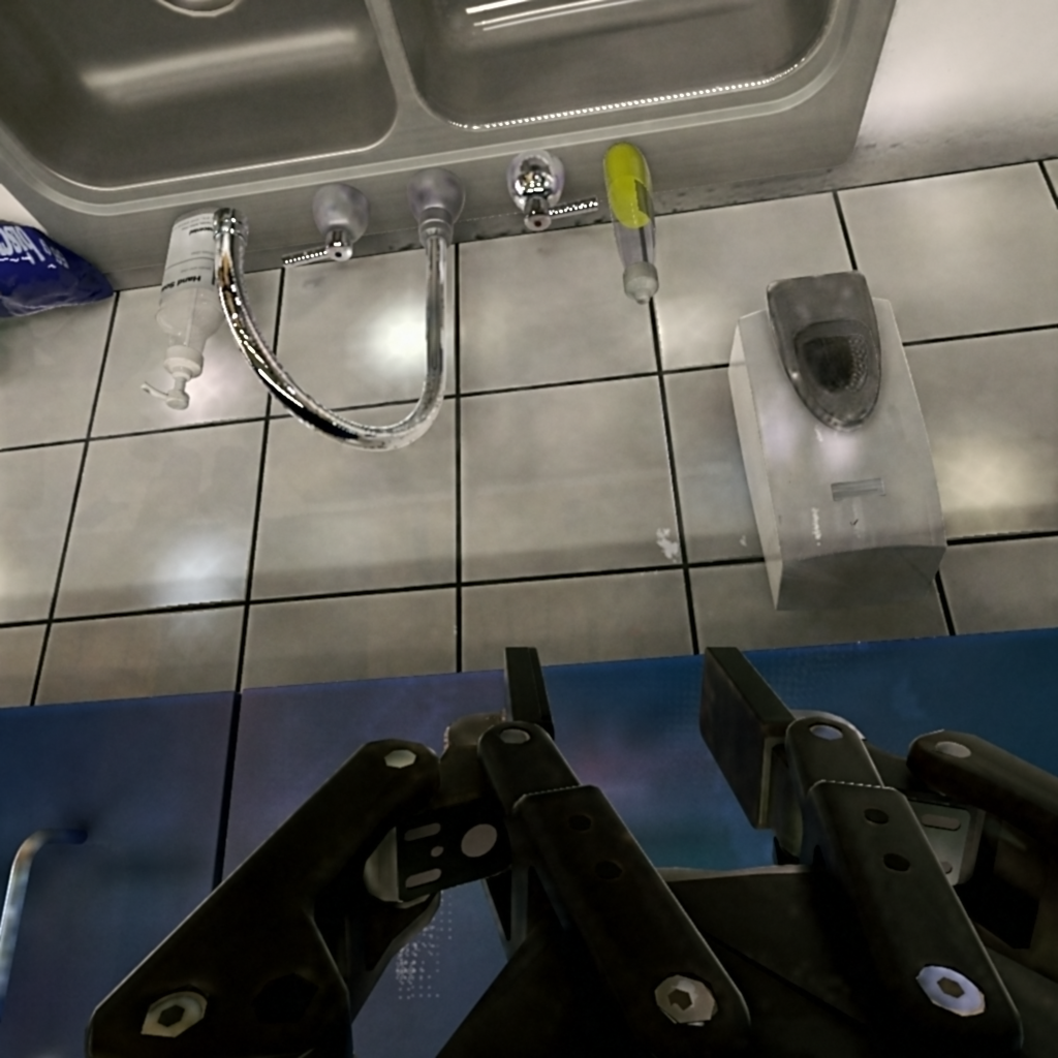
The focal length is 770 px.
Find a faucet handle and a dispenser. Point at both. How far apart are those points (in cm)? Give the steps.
Faucet handle: pixel (538, 211), depth ≈ 73.5 cm
Dispenser: pixel (836, 316), depth ≈ 62.1 cm
Offset across the image ≈ 27.3 cm
Depth offset = 73.5 - 62.1 = 11.4 cm
Straight-line distance = sqrt(offset across the image^2 + depth offset^2) = sqrt(27.3^2 + 11.4^2) = 29.6 cm
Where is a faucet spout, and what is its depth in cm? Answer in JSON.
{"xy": [315, 416], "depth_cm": 56.2}
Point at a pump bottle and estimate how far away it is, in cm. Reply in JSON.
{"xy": [191, 302], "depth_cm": 74.1}
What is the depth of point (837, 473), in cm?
58.7
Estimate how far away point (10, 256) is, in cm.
79.6
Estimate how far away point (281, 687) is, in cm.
28.9
